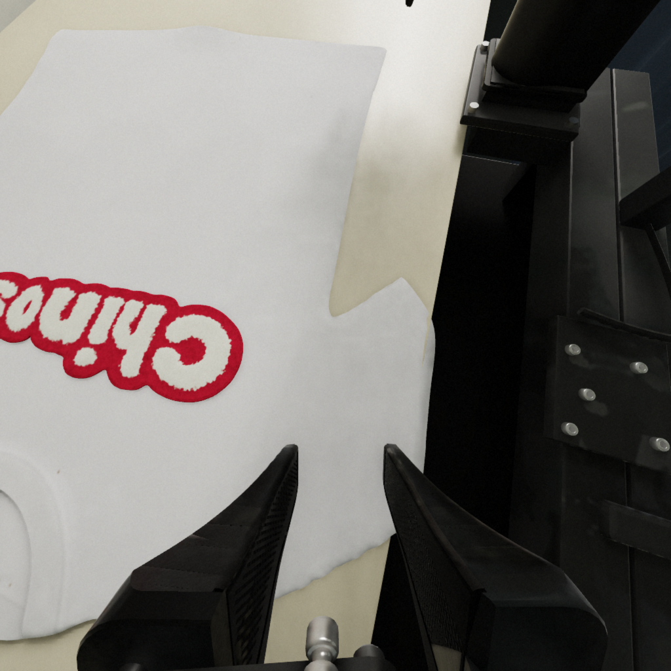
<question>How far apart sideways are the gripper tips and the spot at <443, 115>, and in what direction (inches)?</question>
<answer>right 4.8</answer>
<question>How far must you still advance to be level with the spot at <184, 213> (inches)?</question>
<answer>5.5</answer>
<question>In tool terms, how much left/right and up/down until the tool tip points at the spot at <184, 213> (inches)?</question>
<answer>left 6.3, then up 6.8</answer>
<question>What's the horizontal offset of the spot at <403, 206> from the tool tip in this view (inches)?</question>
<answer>right 2.6</answer>
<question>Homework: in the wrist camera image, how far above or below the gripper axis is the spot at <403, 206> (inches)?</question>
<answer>up 7.0</answer>
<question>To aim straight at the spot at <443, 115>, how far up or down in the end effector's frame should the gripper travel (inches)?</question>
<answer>up 11.7</answer>
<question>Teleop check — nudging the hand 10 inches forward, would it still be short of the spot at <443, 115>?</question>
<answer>No</answer>
